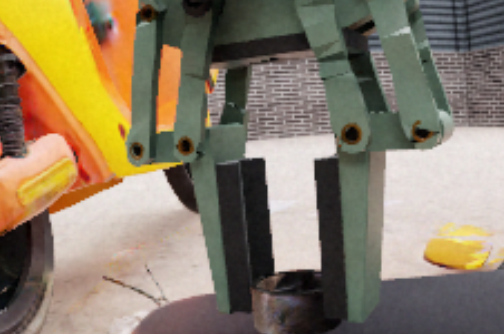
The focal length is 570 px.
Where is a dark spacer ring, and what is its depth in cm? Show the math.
Position in the image: (291, 310)
Edges: (254, 309), (323, 299)
Apparent size = √((323 - 254)² + (309 - 299)²) = 70 px
True size ≈ 2.2 cm
Depth = focal length × true size / apparent size = 570 × 2.2 / 70 = 17.9 cm
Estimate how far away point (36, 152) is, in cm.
79.1
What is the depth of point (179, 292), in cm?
103.3
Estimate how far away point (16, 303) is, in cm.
78.0
